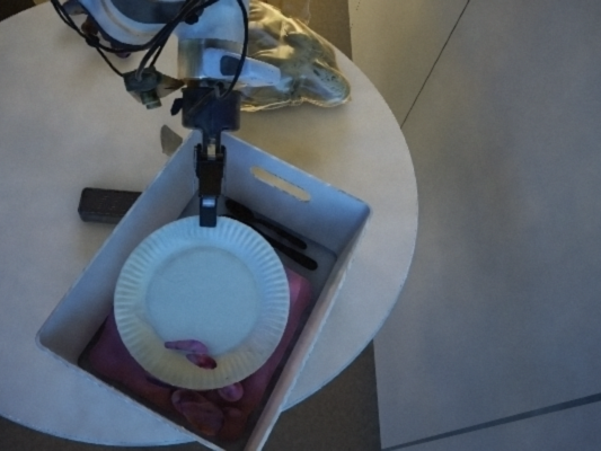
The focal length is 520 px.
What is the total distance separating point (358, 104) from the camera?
1055mm

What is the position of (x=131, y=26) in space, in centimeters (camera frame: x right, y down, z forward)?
(-19.6, -23.0, 60.1)

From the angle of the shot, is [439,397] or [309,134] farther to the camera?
[439,397]

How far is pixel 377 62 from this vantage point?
217.2 centimetres

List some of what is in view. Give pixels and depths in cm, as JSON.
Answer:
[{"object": "white plate", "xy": [232, 283], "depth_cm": 69.7}, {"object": "black plastic spoon", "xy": [232, 205], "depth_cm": 88.8}]

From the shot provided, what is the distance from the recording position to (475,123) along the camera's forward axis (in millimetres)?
1279

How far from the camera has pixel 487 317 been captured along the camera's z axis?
1161 mm

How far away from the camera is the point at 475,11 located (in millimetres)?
1318

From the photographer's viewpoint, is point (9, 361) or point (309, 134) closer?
point (9, 361)

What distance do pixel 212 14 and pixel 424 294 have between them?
1.11 m

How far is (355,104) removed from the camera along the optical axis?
105.4cm

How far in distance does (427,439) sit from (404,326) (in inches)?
13.78

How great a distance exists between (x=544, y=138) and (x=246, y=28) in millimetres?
728

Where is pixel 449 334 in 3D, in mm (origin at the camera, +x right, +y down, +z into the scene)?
(380, 278, 1343)

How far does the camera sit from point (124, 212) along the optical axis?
32.70 inches

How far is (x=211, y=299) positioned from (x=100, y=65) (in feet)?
1.86

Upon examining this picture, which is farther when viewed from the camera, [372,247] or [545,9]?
[545,9]

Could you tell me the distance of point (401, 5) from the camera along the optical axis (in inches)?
74.76
